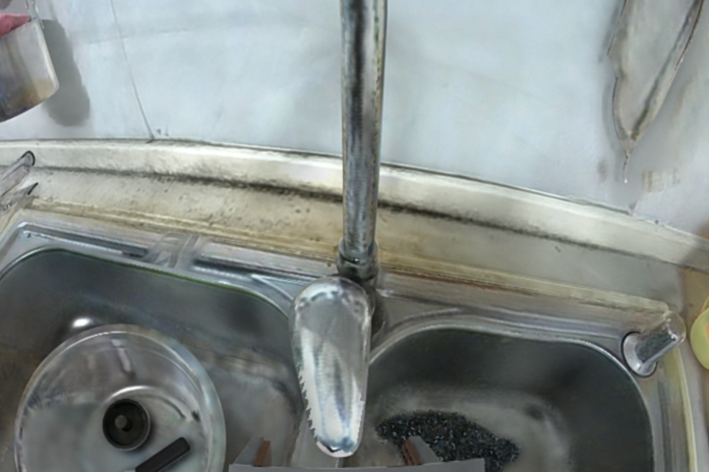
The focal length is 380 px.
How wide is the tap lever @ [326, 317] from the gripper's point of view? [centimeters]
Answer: 4.1
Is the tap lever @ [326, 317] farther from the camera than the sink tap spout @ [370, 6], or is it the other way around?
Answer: tap lever
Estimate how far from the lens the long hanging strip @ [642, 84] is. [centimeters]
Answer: 20.7
